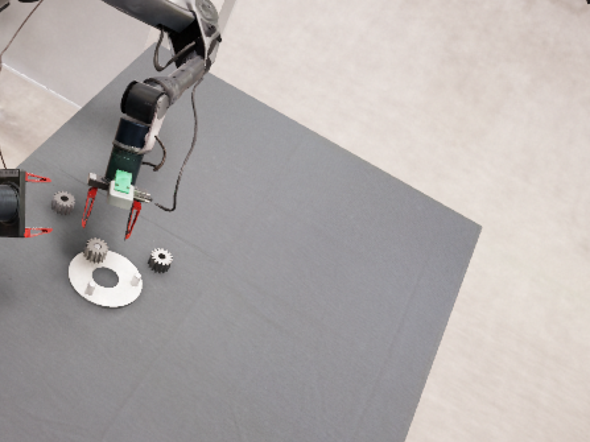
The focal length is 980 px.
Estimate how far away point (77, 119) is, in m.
2.081
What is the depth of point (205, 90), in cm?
229.5
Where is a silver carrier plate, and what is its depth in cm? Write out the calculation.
Position in the image: (115, 296)
Edge pixels: (68, 279), (140, 279)
Apparent span = 140 - 68 = 72 px
Real span ≈ 12.9 cm
Distance from the camera = focal length × real span / apparent span = 980 × 12.9 / 72 = 175.6 cm
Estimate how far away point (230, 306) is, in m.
1.839
